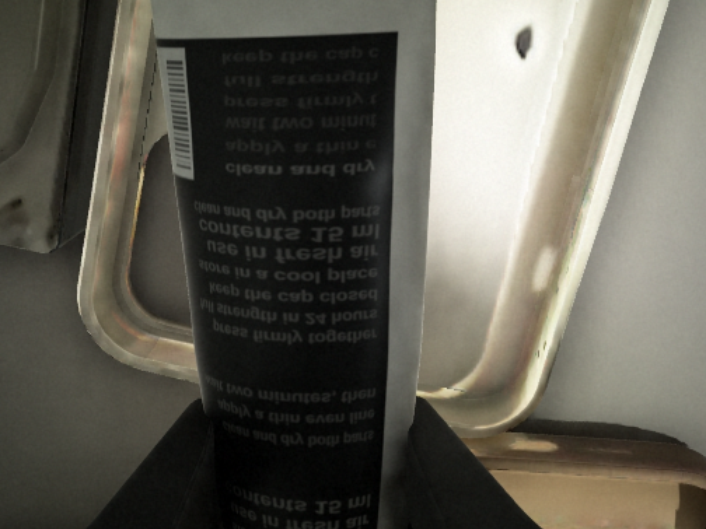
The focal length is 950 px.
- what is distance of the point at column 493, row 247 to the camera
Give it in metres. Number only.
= 0.168
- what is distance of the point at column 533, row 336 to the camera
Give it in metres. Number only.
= 0.172
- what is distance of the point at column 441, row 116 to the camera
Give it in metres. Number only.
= 0.162
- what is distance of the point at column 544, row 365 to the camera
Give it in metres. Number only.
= 0.162
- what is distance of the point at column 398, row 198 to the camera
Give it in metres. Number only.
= 0.092
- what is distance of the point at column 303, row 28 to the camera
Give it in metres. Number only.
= 0.089
